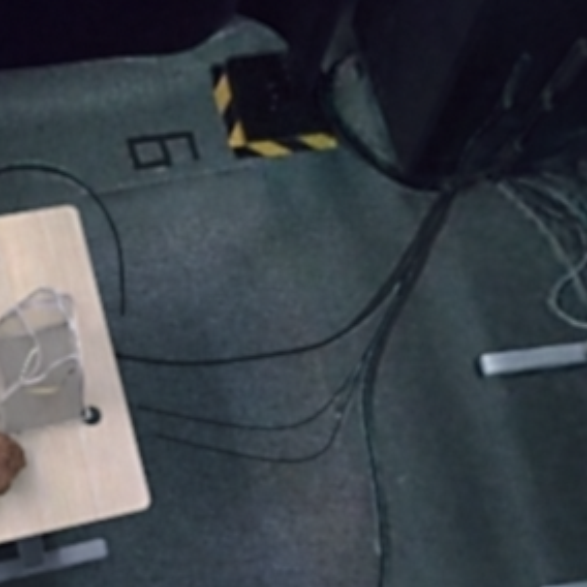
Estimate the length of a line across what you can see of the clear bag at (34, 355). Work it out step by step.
Physical size ≈ 29.9 cm
Edges: (24, 299), (48, 427)
Size in pixels = √((48 - 24)² + (427 - 299)²) = 130 px
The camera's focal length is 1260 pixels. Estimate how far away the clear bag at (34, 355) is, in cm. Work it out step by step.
Distance from the camera = focal length × physical size / size in pixels = 1260 × 29.9 / 130 = 289.8 cm
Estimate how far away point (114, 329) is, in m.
3.681
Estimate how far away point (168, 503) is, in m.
3.543
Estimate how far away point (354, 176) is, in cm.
396.4
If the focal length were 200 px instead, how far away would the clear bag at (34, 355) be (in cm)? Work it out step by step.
Distance from the camera = focal length × physical size / size in pixels = 200 × 29.9 / 130 = 46.0 cm
